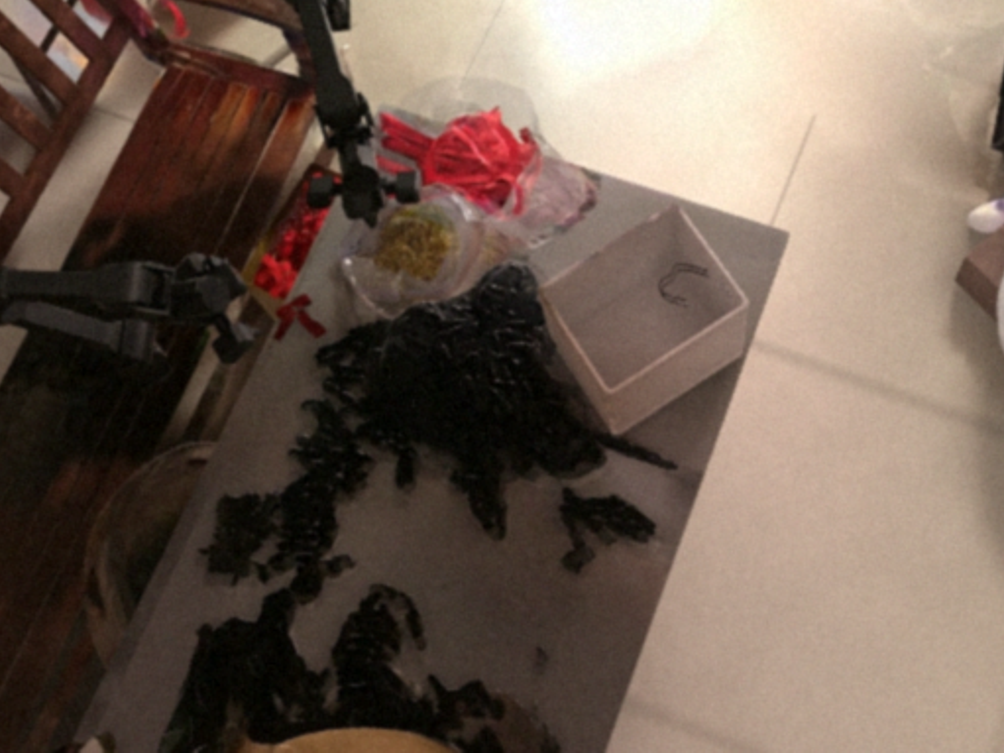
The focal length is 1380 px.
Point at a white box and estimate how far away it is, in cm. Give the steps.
Location: (629, 313)
Edges: (569, 367), (722, 267)
Span in pixels = √((722 - 569)² + (367 - 267)²) = 183 px
Real span ≈ 31.2 cm
Depth = focal length × real span / span in pixels = 1380 × 31.2 / 183 = 235.3 cm
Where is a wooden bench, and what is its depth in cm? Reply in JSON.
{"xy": [185, 126], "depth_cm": 287.2}
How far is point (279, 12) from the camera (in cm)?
268.6
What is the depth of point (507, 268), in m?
2.42
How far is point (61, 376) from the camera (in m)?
2.69
